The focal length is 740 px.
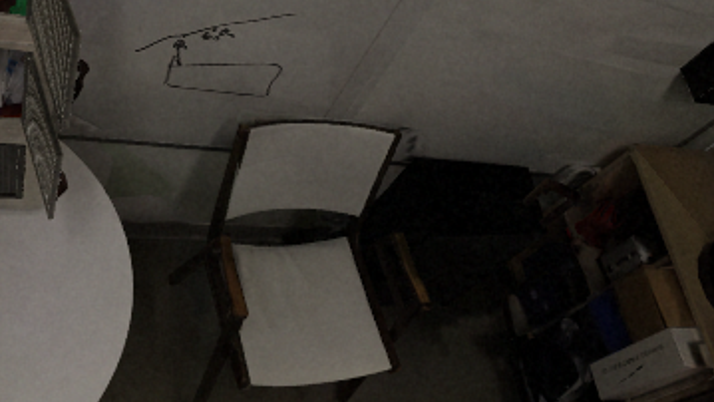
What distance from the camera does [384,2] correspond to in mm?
1602

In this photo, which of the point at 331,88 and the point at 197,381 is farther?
the point at 197,381

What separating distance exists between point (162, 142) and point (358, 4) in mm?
665

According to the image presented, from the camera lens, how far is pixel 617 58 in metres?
1.947

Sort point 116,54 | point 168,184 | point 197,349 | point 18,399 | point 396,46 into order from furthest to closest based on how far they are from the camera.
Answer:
point 197,349
point 168,184
point 396,46
point 116,54
point 18,399

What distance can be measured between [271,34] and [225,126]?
0.364m

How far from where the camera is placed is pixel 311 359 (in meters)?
2.002

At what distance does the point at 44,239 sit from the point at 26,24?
0.587m

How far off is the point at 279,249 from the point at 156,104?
0.621 meters

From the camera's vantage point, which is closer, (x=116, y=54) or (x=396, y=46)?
(x=116, y=54)

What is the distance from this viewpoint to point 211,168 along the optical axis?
210.5 cm

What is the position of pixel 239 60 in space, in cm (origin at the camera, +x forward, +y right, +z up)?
(168.5, -26.9, 32.0)

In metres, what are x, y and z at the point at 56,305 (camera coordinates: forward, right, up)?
(1.449, -0.603, -0.210)

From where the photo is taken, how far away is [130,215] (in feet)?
7.466

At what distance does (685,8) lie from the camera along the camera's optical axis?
181.0 centimetres

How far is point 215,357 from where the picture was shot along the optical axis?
74.19 inches

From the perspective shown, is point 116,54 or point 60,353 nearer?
point 60,353

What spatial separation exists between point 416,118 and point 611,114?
593 mm

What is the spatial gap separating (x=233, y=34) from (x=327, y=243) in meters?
0.828

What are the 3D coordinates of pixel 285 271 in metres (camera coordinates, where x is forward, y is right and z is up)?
(2.153, -0.210, -0.206)

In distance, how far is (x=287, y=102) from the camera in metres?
1.863

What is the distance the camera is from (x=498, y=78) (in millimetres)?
1933

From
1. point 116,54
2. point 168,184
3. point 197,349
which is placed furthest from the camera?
point 197,349
